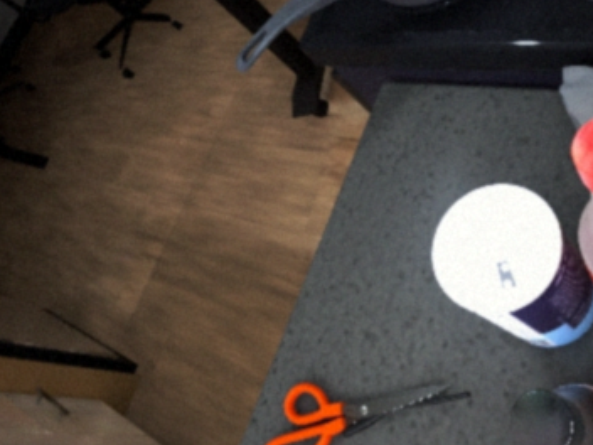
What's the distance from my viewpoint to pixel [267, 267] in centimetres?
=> Approximately 186.4 cm
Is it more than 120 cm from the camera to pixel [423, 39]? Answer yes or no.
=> No
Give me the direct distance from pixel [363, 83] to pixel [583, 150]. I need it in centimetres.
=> Approximately 53.0 cm
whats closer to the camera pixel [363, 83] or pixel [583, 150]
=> Pixel [583, 150]
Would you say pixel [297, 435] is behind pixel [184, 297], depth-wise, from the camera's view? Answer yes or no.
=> No
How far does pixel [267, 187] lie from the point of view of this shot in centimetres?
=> Approximately 200.5 cm
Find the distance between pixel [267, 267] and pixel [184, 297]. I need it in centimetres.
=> Approximately 38.3 cm
